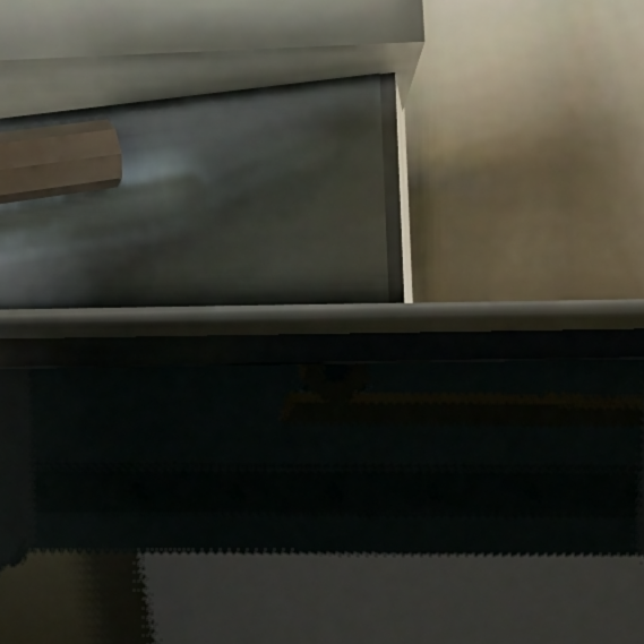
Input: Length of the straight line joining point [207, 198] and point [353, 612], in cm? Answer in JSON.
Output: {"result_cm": 3.4}
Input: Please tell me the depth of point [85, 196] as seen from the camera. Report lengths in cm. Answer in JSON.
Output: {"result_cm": 8.8}
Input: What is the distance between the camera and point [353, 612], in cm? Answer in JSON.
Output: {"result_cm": 7.8}
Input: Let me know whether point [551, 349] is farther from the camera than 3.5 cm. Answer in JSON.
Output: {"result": true}
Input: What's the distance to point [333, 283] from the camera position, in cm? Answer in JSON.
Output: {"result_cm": 9.0}
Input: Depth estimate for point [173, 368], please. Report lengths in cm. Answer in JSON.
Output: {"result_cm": 7.5}
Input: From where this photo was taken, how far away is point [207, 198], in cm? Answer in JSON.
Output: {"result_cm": 8.9}
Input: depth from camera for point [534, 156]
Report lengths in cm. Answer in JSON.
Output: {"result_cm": 15.2}
